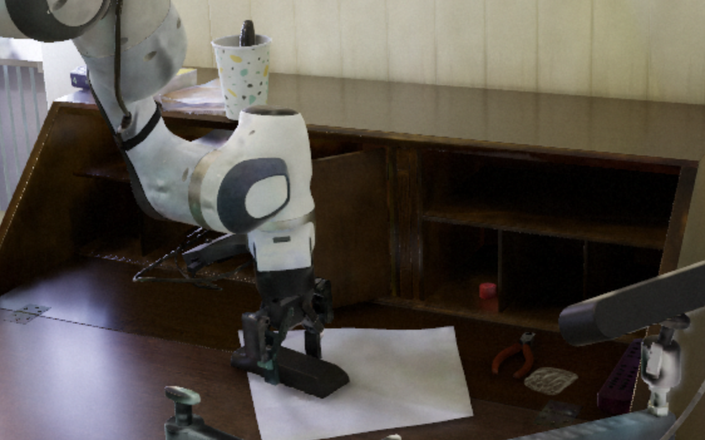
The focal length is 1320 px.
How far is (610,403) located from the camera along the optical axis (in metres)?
1.564

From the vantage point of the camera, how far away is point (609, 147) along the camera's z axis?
1711 mm

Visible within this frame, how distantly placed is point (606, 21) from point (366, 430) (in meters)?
0.747

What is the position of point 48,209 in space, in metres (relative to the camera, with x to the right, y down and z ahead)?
(-0.479, -0.016, 2.059)

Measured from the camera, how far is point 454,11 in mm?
2033

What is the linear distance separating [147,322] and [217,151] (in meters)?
0.441

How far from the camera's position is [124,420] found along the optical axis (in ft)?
5.284

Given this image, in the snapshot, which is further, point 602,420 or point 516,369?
point 516,369

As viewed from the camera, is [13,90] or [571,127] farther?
[13,90]

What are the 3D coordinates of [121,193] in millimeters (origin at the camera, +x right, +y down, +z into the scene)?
(-394, -45, 2231)

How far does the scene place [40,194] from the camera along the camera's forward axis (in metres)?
2.038

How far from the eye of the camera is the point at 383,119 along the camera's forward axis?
1.880 metres

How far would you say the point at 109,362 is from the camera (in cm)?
175.4

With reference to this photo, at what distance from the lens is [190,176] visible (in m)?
1.495

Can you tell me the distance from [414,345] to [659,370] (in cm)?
79.7

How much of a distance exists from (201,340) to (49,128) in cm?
47.1
